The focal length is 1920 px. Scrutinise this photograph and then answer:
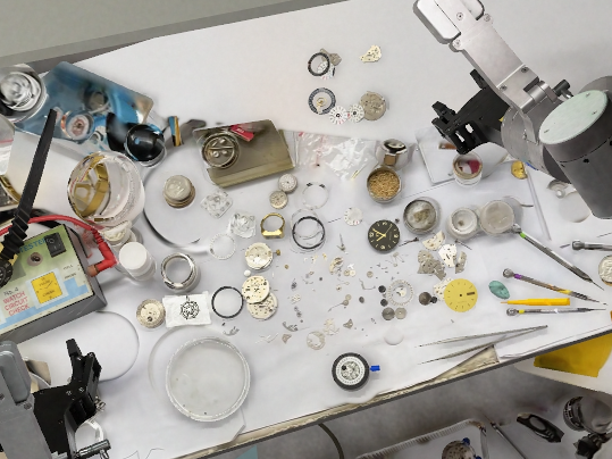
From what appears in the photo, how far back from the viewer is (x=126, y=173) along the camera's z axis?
1.733 metres

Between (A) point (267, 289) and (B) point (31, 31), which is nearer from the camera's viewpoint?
(B) point (31, 31)

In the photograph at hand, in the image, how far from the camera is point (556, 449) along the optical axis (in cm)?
187.9

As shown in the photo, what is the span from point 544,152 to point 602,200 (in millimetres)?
66

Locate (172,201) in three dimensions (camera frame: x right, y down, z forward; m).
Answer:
(-0.124, -0.026, 1.776)

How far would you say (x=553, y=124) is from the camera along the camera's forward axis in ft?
4.671

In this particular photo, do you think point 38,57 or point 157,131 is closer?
point 38,57

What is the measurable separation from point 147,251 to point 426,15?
391 millimetres

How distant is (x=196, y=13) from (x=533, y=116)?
31.9 cm

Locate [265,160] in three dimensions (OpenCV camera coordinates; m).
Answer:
(-0.038, -0.064, 1.780)

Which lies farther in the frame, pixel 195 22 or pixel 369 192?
pixel 369 192

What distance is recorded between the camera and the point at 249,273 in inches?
69.27

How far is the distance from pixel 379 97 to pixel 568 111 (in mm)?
380

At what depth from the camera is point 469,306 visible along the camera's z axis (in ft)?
5.680

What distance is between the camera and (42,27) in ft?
4.199

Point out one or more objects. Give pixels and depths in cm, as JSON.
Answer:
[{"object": "olive tray", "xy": [236, 158], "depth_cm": 177.9}, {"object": "translucent round dish", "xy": [198, 380], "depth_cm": 174.0}]

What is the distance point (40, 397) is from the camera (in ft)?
5.153

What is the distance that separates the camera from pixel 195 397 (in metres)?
1.737
